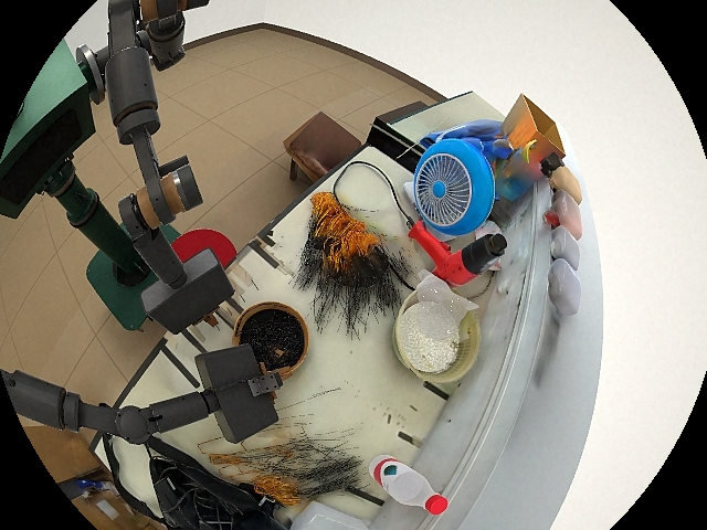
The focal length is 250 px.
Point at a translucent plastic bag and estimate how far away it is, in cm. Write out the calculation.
Location: (438, 310)
Opposite edges: (419, 330), (449, 288)
Apparent span = √((449 − 419)² + (330 − 288)²) = 52 px
True span ≈ 10.9 cm
Depth = focal length × true span / apparent span = 250 × 10.9 / 52 = 52.4 cm
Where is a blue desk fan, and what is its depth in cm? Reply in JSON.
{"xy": [477, 178], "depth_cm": 49.6}
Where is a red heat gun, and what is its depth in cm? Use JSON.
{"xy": [462, 274], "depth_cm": 50.5}
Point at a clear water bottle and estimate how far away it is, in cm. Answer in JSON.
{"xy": [399, 476], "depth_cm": 31.2}
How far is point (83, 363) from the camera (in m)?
0.75
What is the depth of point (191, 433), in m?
0.35
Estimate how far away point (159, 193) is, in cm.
20.2
